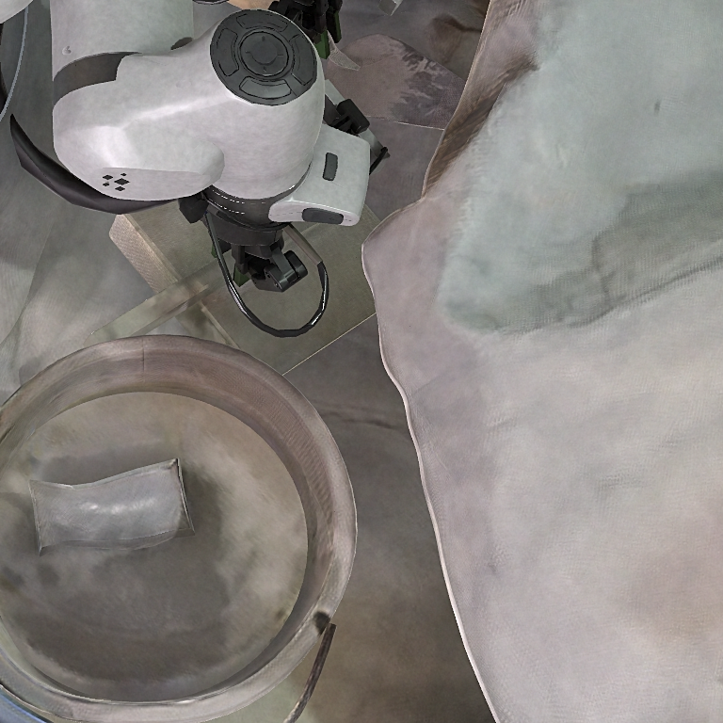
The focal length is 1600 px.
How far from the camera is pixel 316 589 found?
114.7 centimetres

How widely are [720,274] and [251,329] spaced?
0.46 meters

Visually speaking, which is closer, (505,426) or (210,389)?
(505,426)

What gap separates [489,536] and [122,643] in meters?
0.28

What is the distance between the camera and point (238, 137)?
1028 millimetres

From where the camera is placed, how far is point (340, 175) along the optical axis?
3.779 ft

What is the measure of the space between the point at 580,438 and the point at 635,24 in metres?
0.29

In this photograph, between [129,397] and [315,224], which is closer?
[129,397]

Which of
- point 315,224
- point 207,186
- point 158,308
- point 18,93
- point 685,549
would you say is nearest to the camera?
point 685,549

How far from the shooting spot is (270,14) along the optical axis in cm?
102.3

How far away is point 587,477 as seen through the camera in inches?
40.40

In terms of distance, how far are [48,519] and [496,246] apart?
0.38m

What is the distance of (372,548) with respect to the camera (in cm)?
133.6

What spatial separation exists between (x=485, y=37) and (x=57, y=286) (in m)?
0.44

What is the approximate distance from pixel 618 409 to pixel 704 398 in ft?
0.18

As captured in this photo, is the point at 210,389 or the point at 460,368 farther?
the point at 210,389

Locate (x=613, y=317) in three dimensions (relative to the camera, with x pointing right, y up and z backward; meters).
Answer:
(0.160, 0.028, -1.016)

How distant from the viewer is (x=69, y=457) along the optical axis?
1.18m

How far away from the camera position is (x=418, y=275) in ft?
3.63

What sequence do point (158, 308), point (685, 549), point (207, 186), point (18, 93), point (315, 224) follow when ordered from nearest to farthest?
point (685, 549) → point (207, 186) → point (18, 93) → point (158, 308) → point (315, 224)

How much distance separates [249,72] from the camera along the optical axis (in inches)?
39.43

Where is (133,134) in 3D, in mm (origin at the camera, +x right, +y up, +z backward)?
(-146, 145, -1021)

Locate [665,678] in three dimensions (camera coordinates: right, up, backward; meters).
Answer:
(0.193, -0.201, -1.013)
